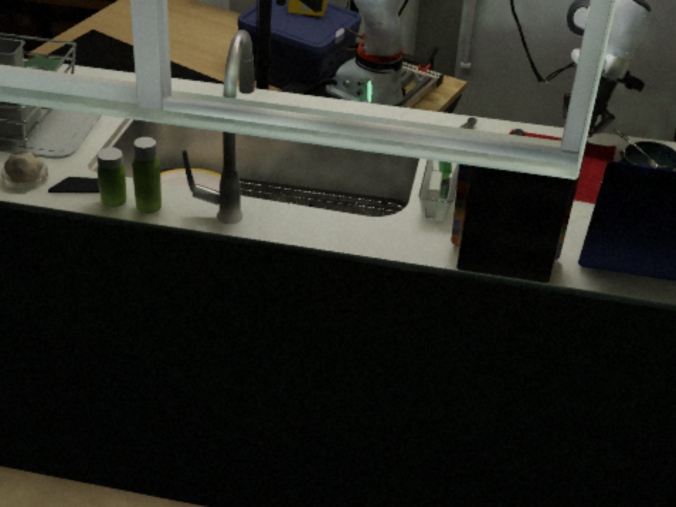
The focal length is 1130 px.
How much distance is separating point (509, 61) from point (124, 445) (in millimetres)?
1847

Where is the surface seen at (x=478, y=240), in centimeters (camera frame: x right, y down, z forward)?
(28.6, -2.7, 234.6)

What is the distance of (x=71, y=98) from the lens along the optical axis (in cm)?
223.0

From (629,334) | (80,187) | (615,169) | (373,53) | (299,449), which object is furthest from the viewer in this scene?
(373,53)

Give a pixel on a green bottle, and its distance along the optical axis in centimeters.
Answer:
(146,159), 242.8 centimeters

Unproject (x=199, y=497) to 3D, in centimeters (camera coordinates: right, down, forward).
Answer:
(-37.2, 65.6, 299.7)

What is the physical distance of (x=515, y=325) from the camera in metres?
2.45

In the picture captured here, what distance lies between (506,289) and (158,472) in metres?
1.12

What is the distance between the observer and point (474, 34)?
3.81m

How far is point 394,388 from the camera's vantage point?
103.48 inches

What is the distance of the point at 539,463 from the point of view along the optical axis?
2.68m

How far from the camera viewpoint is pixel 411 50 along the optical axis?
4614mm

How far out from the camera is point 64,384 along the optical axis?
2839mm

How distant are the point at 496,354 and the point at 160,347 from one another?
796 mm

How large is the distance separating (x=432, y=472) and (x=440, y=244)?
628mm

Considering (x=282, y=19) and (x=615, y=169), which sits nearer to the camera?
(x=615, y=169)

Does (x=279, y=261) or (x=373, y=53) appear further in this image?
(x=373, y=53)

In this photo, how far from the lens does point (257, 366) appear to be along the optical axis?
267.1 cm

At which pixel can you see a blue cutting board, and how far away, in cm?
[629,214], 228.1 cm
